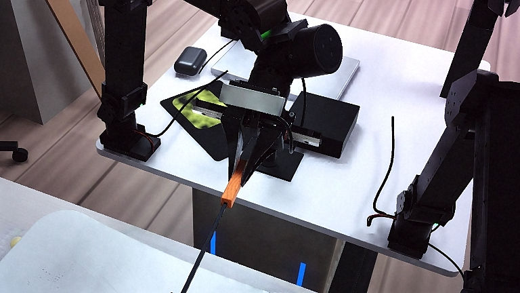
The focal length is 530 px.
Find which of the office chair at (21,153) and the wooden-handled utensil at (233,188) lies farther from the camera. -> the office chair
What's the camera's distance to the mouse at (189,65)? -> 1.29 m
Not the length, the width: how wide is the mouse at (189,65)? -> 0.06 m
